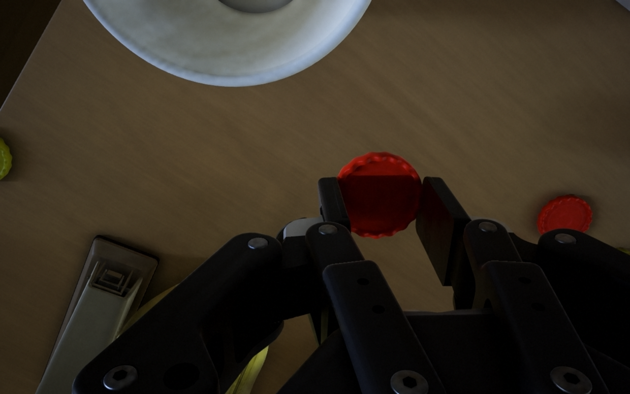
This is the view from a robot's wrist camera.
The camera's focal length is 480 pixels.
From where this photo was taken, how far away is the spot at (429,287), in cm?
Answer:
about 31.9 cm
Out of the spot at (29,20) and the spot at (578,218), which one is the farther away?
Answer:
the spot at (29,20)
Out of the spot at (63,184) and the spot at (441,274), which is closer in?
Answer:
the spot at (441,274)
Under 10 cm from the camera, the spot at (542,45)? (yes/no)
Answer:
no
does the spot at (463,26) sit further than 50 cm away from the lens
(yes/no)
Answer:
no
